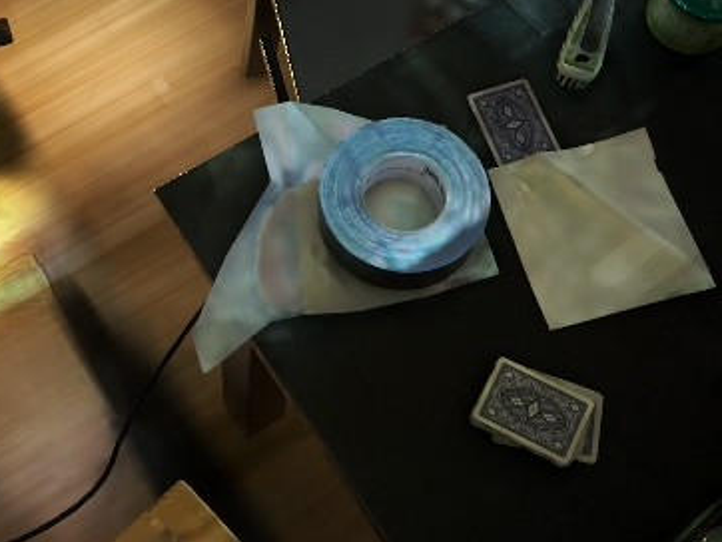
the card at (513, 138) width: 64 millimeters.
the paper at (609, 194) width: 160 millimeters.
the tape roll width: 155 millimeters.
